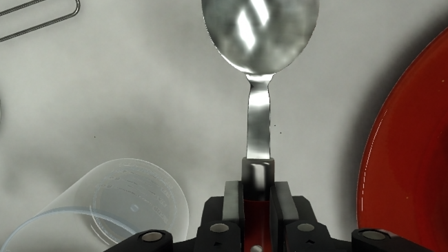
Q: left/right + up/down from the tool axis to the small steel ladle
(in cm) Return JSON. Positive means left and up.
A: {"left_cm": 14.0, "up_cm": 7.5}
Q: How far forward along the tool axis does the small steel ladle sit relative to the gripper's fingertips, in cm? Return JSON.
A: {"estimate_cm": 10.5}
